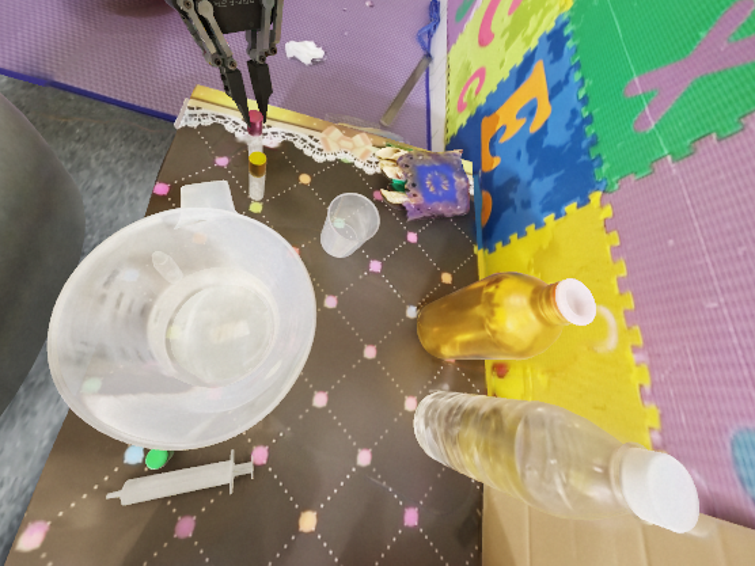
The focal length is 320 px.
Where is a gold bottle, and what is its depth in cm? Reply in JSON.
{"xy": [516, 330], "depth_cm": 25.3}
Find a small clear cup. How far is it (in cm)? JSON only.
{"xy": [352, 212], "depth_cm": 38.4}
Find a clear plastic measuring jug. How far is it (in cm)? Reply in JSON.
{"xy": [125, 323], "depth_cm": 22.8}
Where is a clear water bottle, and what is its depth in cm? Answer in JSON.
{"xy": [486, 432], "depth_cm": 24.1}
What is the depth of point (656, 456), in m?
0.158
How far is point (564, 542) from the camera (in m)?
0.271
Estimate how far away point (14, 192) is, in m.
0.343
